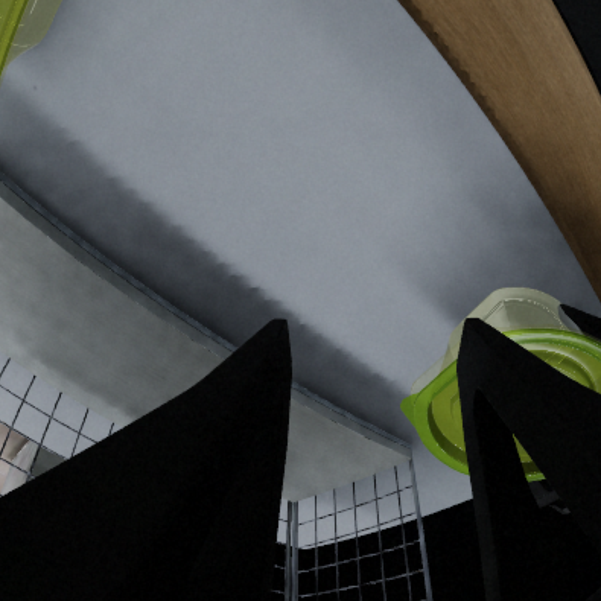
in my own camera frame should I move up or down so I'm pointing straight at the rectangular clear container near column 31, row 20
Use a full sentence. To aim directly at the rectangular clear container near column 31, row 20, the end effector must shift, in its own camera frame, up.
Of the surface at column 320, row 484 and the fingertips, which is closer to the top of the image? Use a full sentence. The fingertips are nearer the top of the image than the surface at column 320, row 484.
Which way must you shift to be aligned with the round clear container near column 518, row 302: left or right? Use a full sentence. For alignment with the round clear container near column 518, row 302, the direction of travel is right.
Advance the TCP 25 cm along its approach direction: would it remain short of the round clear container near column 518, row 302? No
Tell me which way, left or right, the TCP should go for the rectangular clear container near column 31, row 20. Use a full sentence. Compared with the jaws, the rectangular clear container near column 31, row 20 is off to the left.
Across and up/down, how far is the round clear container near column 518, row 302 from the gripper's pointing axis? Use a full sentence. To center the round clear container near column 518, row 302 on the tool axis, the gripper moves 7.7 cm to the right and 6.5 cm down.
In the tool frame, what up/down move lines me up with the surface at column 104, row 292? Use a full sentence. The up/down offset of the surface at column 104, row 292 from the tool axis, in the gripper's frame, is 7.0 cm down.
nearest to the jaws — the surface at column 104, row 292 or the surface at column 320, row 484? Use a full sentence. Of the surface at column 104, row 292 and the surface at column 320, row 484, the one closer to the gripper's fingertips is the surface at column 104, row 292.
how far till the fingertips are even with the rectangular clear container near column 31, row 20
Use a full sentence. Only counting the approach direction, the rectangular clear container near column 31, row 20 is forward of the fingertip plane by 8.9 cm.
